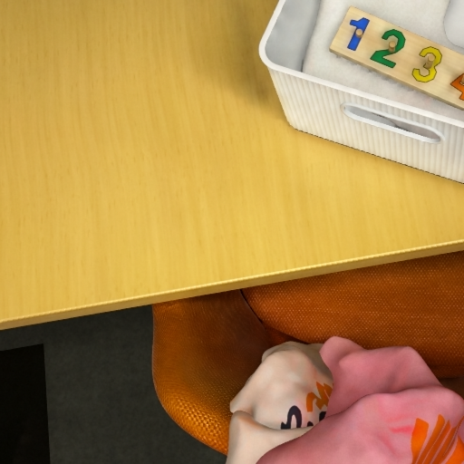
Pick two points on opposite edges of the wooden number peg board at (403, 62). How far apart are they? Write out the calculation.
Real span ≈ 5.5 cm
Edges: (395, 81), (416, 34)
Span in the image = √((416 - 395)² + (81 - 34)²) = 51 px
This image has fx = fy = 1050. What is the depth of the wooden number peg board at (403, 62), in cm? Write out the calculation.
Depth = focal length × real span / span in the image = 1050 × 5.5 / 51 = 113.2 cm
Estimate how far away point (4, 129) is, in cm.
124.3
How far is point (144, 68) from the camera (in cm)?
124.3
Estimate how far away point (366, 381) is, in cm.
97.0
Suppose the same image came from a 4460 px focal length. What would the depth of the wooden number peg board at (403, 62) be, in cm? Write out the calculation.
Depth = focal length × real span / span in the image = 4460 × 5.5 / 51 = 481.0 cm
